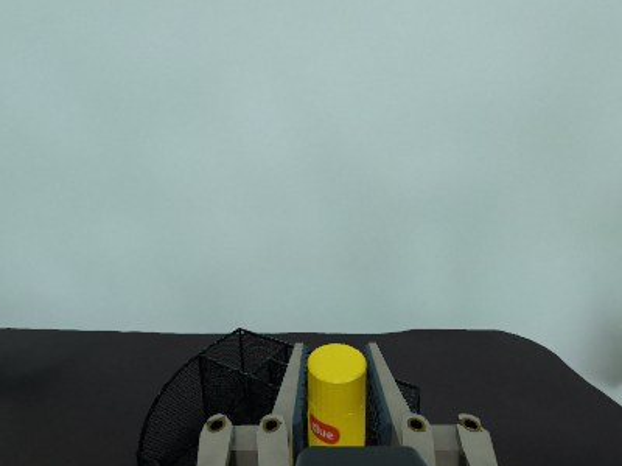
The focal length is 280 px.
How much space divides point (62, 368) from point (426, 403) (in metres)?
0.550

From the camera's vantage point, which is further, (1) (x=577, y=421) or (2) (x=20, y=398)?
(2) (x=20, y=398)

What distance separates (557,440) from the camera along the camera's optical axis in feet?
0.929

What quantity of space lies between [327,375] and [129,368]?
45.3 cm

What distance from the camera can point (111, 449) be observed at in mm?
311

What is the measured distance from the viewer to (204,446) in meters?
0.088

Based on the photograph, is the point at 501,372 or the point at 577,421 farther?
the point at 501,372

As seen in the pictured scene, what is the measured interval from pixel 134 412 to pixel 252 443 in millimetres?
372

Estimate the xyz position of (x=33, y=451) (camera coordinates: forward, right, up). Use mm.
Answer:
(316, -299, -241)

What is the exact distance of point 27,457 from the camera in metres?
0.309

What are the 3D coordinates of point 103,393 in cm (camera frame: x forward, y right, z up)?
(39.8, -28.3, -22.7)

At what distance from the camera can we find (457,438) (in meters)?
0.088

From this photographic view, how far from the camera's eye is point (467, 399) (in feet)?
1.132

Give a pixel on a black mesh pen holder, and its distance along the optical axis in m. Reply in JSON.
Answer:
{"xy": [269, 361], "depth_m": 0.290}

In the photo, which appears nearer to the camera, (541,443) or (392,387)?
(392,387)

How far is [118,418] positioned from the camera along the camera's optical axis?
35.3 cm

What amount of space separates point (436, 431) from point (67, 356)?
621 mm

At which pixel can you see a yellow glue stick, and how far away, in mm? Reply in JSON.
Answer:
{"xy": [327, 407], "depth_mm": 133}

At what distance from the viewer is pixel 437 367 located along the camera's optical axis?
1.343 ft
